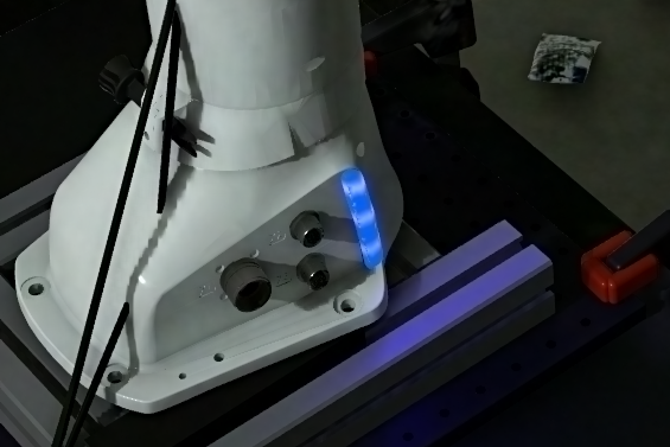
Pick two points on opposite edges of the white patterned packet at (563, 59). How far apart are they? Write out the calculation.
Physical size ≈ 4.4 cm
Edges: (533, 56), (590, 62)
Size in pixels = sqrt((590 - 533)^2 + (62 - 56)^2) = 57 px
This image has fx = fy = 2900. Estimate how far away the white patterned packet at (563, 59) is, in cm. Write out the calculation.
Distance from the camera = focal length * physical size / size in pixels = 2900 * 4.4 / 57 = 223.9 cm
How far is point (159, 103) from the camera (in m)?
1.520
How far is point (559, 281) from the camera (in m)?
1.676
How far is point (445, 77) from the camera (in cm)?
182.0
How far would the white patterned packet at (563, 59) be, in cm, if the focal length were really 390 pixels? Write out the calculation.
Distance from the camera = focal length * physical size / size in pixels = 390 * 4.4 / 57 = 30.1 cm
